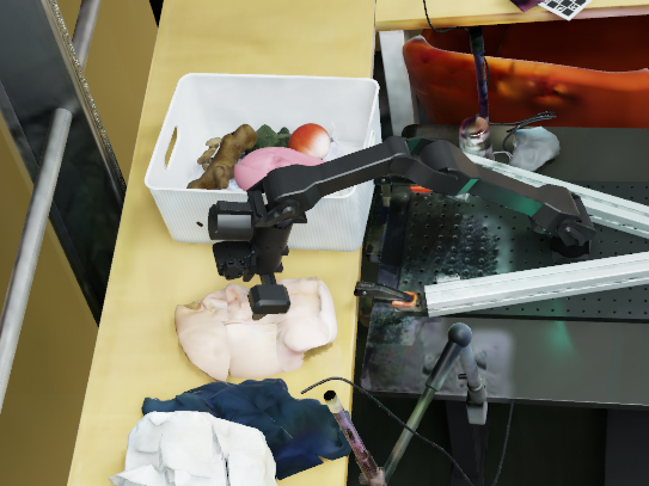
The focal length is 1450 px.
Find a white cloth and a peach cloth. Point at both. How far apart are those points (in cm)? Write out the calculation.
White cloth: pixel (155, 484), depth ~ 226.4 cm
Peach cloth: pixel (202, 326), depth ~ 246.5 cm
Gap in the image plane ~ 24.5 cm
Depth gap = 246.5 - 226.4 = 20.1 cm
Total distance = sqrt(gap in the image plane**2 + depth gap**2) = sqrt(24.5**2 + 20.1**2) = 31.7 cm
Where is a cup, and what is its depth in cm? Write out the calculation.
Pixel: (475, 140)
Opposite edges: (459, 143), (489, 137)
Size in the image = sqrt((489 - 459)**2 + (143 - 137)**2) = 31 px
Real size ~ 5.7 cm
Distance = focal length * real size / size in the image = 1450 * 5.7 / 31 = 266.6 cm
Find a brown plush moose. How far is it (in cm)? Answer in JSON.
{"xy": [219, 170], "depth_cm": 263.2}
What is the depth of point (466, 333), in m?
2.14
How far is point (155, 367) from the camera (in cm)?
249.4
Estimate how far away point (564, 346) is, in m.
2.40
